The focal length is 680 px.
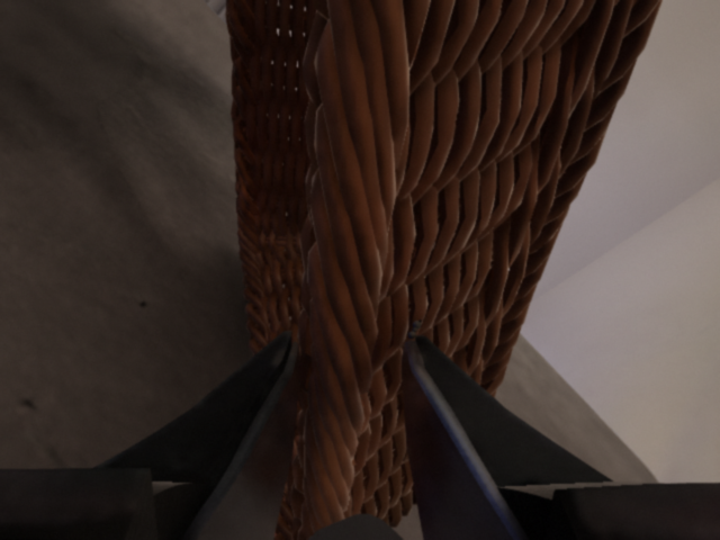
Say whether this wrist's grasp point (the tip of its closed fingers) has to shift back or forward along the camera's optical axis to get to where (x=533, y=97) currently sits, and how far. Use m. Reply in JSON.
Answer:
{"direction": "back", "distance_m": 0.026}

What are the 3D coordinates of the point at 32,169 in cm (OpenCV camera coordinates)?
(-13.4, -4.1, 27.7)

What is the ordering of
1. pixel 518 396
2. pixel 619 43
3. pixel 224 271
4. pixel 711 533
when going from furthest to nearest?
pixel 518 396 → pixel 224 271 → pixel 619 43 → pixel 711 533

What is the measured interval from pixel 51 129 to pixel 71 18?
10.7cm

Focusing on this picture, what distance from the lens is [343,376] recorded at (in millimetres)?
114

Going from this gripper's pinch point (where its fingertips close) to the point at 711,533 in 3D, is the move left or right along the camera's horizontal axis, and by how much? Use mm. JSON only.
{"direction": "right", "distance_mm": 30}

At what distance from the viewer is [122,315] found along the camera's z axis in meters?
0.264

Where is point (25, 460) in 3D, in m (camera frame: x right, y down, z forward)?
(-0.099, 0.056, 0.199)

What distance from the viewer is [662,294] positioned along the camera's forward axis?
97.0cm

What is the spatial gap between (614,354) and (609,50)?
0.902 metres

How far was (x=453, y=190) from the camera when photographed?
0.115m

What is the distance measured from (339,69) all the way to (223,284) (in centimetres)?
26.1

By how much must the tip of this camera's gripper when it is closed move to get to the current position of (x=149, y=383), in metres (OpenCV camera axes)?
(-0.077, 0.024, 0.118)

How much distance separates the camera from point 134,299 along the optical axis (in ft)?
0.902

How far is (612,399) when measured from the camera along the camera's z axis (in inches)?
34.53

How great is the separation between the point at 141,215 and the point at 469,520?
10.31 inches

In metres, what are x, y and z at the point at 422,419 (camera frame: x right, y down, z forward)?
(0.010, 0.024, 0.107)

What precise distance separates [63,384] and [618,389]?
0.799 metres

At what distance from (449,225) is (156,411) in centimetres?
16.9

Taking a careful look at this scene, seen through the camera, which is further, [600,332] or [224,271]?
[600,332]

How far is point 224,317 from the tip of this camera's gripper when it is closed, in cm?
18.7

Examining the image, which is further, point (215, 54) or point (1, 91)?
point (215, 54)

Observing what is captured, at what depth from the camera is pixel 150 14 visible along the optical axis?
454 mm

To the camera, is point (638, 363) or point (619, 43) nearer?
point (619, 43)

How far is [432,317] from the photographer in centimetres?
13.9

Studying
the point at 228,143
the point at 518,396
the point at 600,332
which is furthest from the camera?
the point at 600,332

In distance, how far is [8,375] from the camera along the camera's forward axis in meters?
0.212
